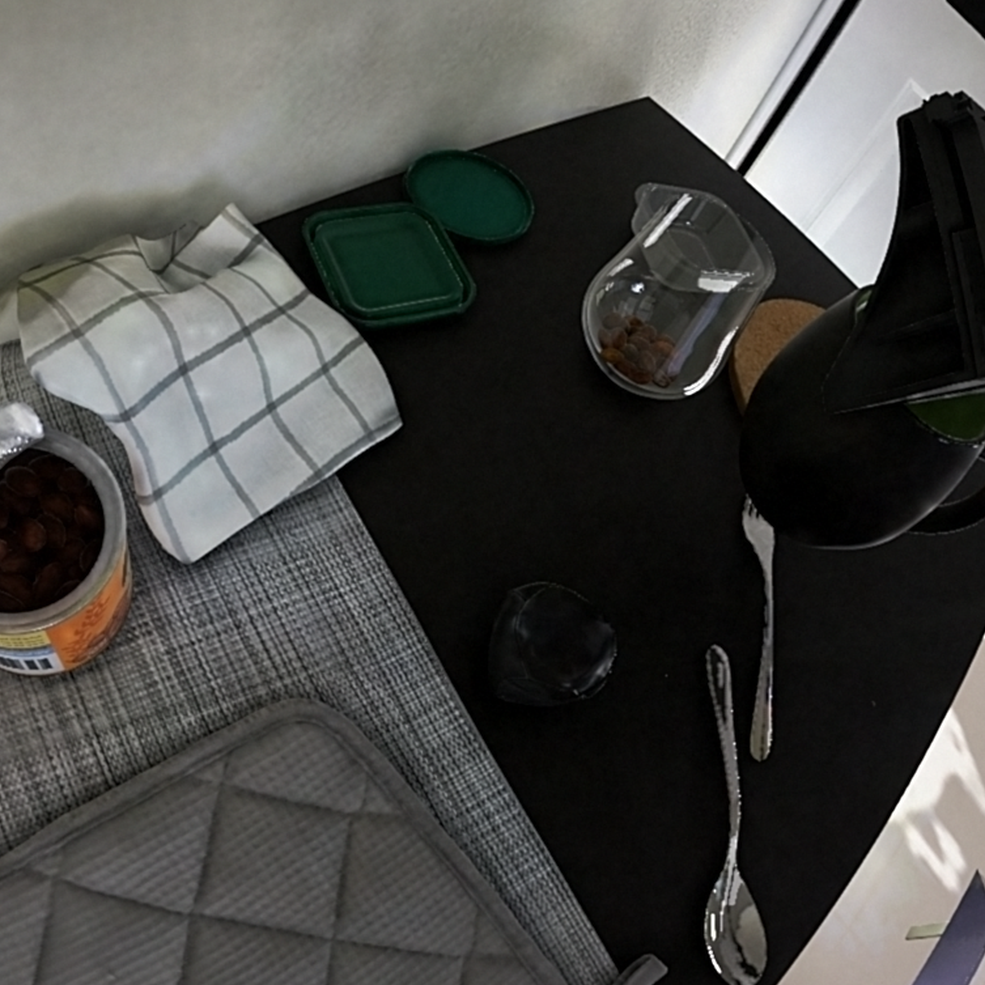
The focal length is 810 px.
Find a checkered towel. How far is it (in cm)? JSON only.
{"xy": [187, 305], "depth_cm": 33.6}
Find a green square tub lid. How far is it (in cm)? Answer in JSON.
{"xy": [424, 277], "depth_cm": 47.5}
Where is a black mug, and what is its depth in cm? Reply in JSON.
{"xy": [870, 471], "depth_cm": 28.9}
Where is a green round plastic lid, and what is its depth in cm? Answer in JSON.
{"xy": [487, 192], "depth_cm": 53.8}
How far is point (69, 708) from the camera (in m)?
0.297
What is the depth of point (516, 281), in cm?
49.8
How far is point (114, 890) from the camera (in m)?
0.251
